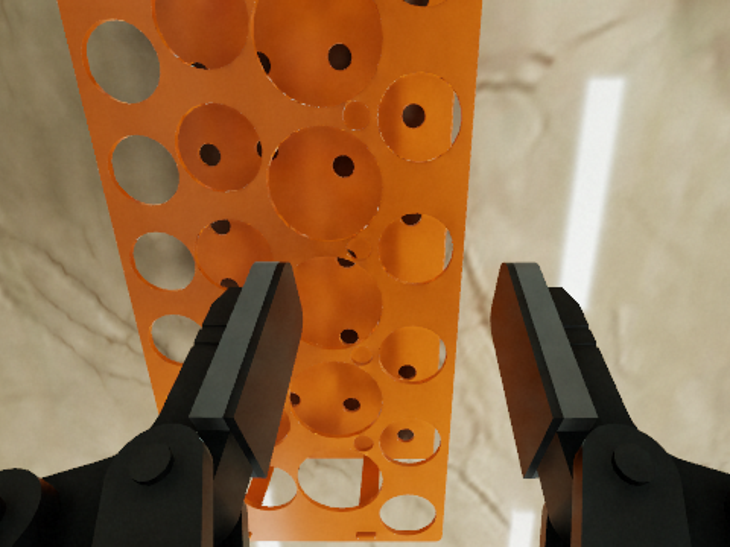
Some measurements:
<question>distance point column 508, row 303 and the orange test tube rack located at column 417, row 170
Use millimeters. Reply in plain English.</question>
<answer>~46 mm</answer>
<question>Less than 90 mm between the lens and the orange test tube rack located at column 417, row 170?</question>
<answer>No</answer>
<question>When you look at this picture and think about how far things are from the camera, which would you say is nearer, point column 105, row 452 or point column 361, row 210? Reply in plain English.</question>
<answer>Point column 361, row 210 is nearer the lens.</answer>
<question>What is the distance between the camera and point column 104, row 140 in millimeters? Reply in plain English.</question>
<answer>Its depth is about 114 mm.</answer>
